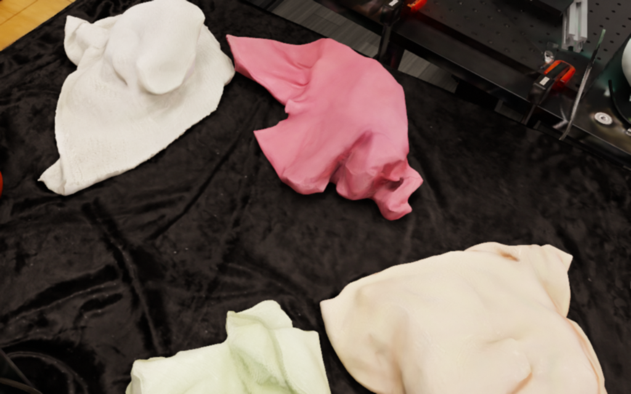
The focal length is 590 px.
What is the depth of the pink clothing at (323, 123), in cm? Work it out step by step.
Actual size ~ 17.0 cm
Edge pixels: (257, 141), (405, 102)
Size in the image = sqrt((405 - 257)**2 + (141 - 102)**2) = 153 px
Depth = focal length * actual size / size in the image = 590 * 17.0 / 153 = 65.6 cm
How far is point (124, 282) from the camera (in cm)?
53.2
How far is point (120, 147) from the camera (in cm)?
61.8
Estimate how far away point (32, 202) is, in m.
0.578
